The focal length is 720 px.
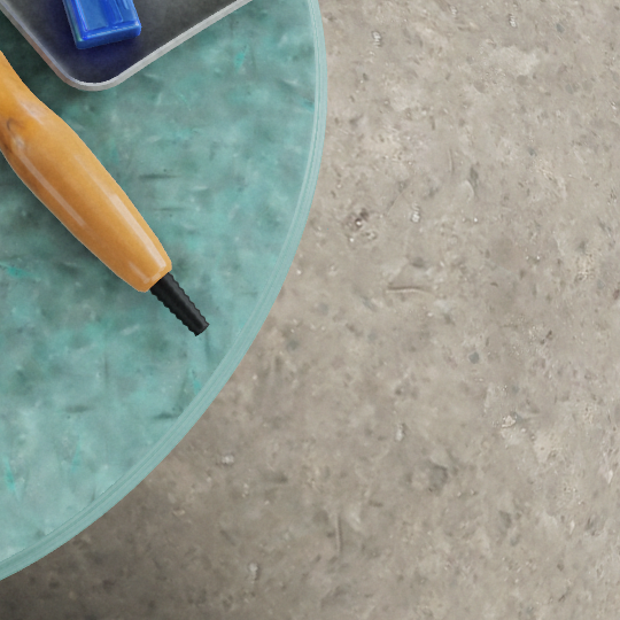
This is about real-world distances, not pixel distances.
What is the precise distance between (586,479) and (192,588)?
0.518 metres

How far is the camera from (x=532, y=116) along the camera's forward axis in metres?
0.889

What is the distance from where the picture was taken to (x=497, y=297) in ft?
2.771

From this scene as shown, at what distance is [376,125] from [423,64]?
0.111 meters

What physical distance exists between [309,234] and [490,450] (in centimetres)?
32.9

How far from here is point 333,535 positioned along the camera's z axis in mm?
751

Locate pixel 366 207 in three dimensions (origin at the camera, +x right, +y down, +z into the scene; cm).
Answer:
(6.3, -11.5, 79.8)

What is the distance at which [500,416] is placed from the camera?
2.731ft

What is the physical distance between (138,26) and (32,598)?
1.946 feet

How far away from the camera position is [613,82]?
947mm

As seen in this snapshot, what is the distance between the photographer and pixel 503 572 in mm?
819

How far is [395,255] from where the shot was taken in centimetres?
80.4

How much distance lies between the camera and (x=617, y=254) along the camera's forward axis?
916 millimetres

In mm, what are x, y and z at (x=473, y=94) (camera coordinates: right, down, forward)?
(203, -272, 862)

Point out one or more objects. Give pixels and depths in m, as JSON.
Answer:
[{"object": "orange handled soldering iron", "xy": [39, 168], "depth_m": 0.225}]
